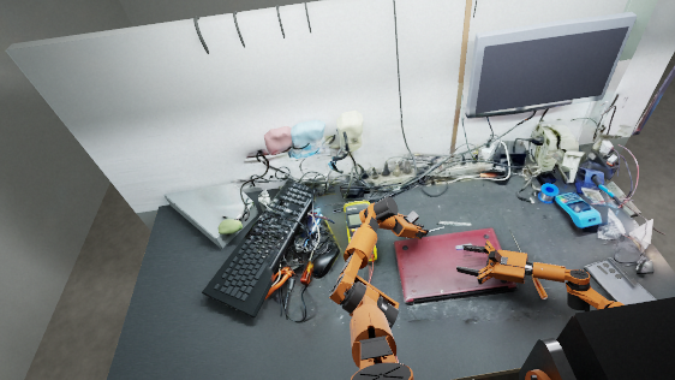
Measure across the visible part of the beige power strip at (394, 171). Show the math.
Real span ≈ 20.9 cm
Edges: (361, 177), (414, 169)
Span in pixels = √((414 - 361)² + (177 - 169)²) = 54 px
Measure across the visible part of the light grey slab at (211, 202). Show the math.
Real span ≈ 19.6 cm
Edges: (192, 224), (229, 184)
Span in pixels = √((229 - 192)² + (224 - 184)²) = 54 px
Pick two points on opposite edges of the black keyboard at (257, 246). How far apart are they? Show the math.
Real span ≈ 46.7 cm
Edges: (228, 305), (291, 180)
Span in pixels = √((291 - 228)² + (305 - 180)²) = 140 px
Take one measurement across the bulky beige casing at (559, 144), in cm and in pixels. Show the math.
Real span ≈ 16.5 cm
Edges: (534, 158), (575, 137)
Span in pixels = √((575 - 534)² + (158 - 137)²) = 46 px
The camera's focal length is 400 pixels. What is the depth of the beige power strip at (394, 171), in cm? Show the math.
Distance from the camera = focal length · real span / span in pixels = 400 · 20.9 / 54 = 154.8 cm
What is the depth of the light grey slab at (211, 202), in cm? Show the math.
Distance from the camera = focal length · real span / span in pixels = 400 · 19.6 / 54 = 145.2 cm
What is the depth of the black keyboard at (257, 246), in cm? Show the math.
Distance from the camera = focal length · real span / span in pixels = 400 · 46.7 / 140 = 133.4 cm
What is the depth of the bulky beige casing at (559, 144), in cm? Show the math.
Distance from the camera = focal length · real span / span in pixels = 400 · 16.5 / 46 = 143.5 cm
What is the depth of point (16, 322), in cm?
188.0
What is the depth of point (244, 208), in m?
1.436
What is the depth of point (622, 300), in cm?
115.2
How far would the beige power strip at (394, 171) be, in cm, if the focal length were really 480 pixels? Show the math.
Distance from the camera = focal length · real span / span in pixels = 480 · 20.9 / 54 = 185.8 cm
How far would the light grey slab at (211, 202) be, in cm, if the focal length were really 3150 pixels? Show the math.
Distance from the camera = focal length · real span / span in pixels = 3150 · 19.6 / 54 = 1143.3 cm
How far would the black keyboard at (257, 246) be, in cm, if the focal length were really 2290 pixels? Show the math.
Distance from the camera = focal length · real span / span in pixels = 2290 · 46.7 / 140 = 763.9 cm
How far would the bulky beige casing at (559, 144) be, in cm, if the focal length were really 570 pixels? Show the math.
Distance from the camera = focal length · real span / span in pixels = 570 · 16.5 / 46 = 204.5 cm
